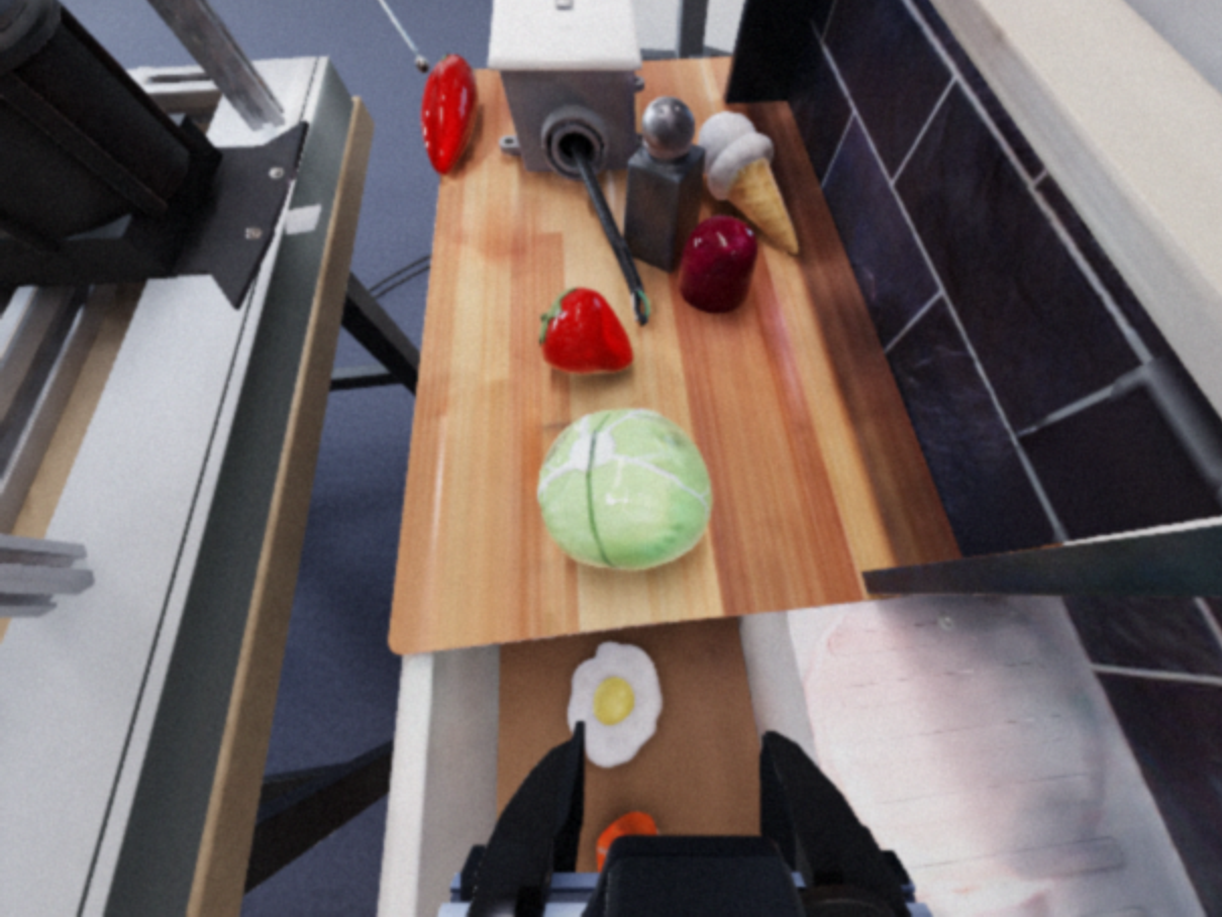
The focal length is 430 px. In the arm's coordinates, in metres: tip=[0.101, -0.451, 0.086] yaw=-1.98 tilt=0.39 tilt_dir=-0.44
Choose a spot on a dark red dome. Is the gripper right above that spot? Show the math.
Dark red dome: at (728, 263)
Spot straight below the gripper: (657, 700)
Offset right in the picture: about 0.032 m
Offset up in the picture: about 0.202 m
Picture right, in the arm's axes = (cos(yaw), sin(yaw)) = (cos(-1.98), sin(-1.98)) = (-0.398, -0.917)
Picture up, in the arm's axes = (-sin(yaw), cos(yaw)) = (0.917, -0.398)
Move = offset right * picture right + offset up * picture up = 0.032 * (-0.398, -0.917) + 0.202 * (0.917, -0.398) = (0.172, -0.110) m
Goal = tip + move = (0.101, -0.451) + (0.172, -0.110) = (0.273, -0.561) m
Distance to move = sqrt(0.172^2 + (-0.110)^2) = 0.204 m
Lined up (within 0.02 m)? 0.204 >= 0.02, so no
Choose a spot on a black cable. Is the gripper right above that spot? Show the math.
Black cable: at (586, 172)
Spot straight below the gripper: (657, 700)
Offset right in the picture: about -0.041 m
Offset up in the picture: about 0.280 m
Picture right, in the arm's axes = (cos(yaw), sin(yaw)) = (cos(-1.98), sin(-1.98)) = (-0.398, -0.917)
Picture up, in the arm's axes = (-sin(yaw), cos(yaw)) = (0.917, -0.398)
Move = offset right * picture right + offset up * picture up = -0.041 * (-0.398, -0.917) + 0.280 * (0.917, -0.398) = (0.273, -0.074) m
Goal = tip + move = (0.101, -0.451) + (0.273, -0.074) = (0.374, -0.525) m
Distance to move = sqrt(0.273^2 + (-0.074)^2) = 0.283 m
Lined up (within 0.02 m)? 0.283 >= 0.02, so no
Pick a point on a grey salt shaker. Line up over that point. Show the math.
Grey salt shaker: at (653, 202)
Spot straight below the gripper: (657, 700)
Offset right in the picture: about -0.004 m
Offset up in the picture: about 0.233 m
Picture right, in the arm's axes = (cos(yaw), sin(yaw)) = (cos(-1.98), sin(-1.98)) = (-0.398, -0.917)
Picture up, in the arm's axes = (-sin(yaw), cos(yaw)) = (0.917, -0.398)
Move = offset right * picture right + offset up * picture up = -0.004 * (-0.398, -0.917) + 0.233 * (0.917, -0.398) = (0.215, -0.089) m
Goal = tip + move = (0.101, -0.451) + (0.215, -0.089) = (0.316, -0.540) m
Distance to move = sqrt(0.215^2 + (-0.089)^2) = 0.233 m
Lined up before the move (within 0.02 m)? 0.233 >= 0.02, so no
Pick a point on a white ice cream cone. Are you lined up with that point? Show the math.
White ice cream cone: at (756, 188)
Spot straight below the gripper: (657, 700)
Offset right in the picture: about 0.055 m
Offset up in the picture: about 0.266 m
Picture right, in the arm's axes = (cos(yaw), sin(yaw)) = (cos(-1.98), sin(-1.98)) = (-0.398, -0.917)
Picture up, in the arm's axes = (-sin(yaw), cos(yaw)) = (0.917, -0.398)
Move = offset right * picture right + offset up * picture up = 0.055 * (-0.398, -0.917) + 0.266 * (0.917, -0.398) = (0.222, -0.156) m
Goal = tip + move = (0.101, -0.451) + (0.222, -0.156) = (0.323, -0.607) m
Distance to move = sqrt(0.222^2 + (-0.156)^2) = 0.271 m
Lined up (within 0.02 m)? 0.271 >= 0.02, so no
